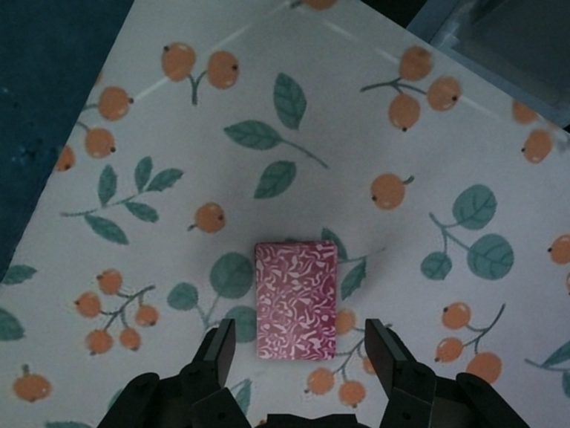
Along the tool axis, the spot at pixel x=257, y=388 sits beyond the tool tip by three centimetres.
Measured along the approach axis, the fingertips are short of the spot at pixel x=467, y=215 by three centimetres.
From the end effector fingertips to the spot at pixel x=509, y=203 it is seventeen centimetres.
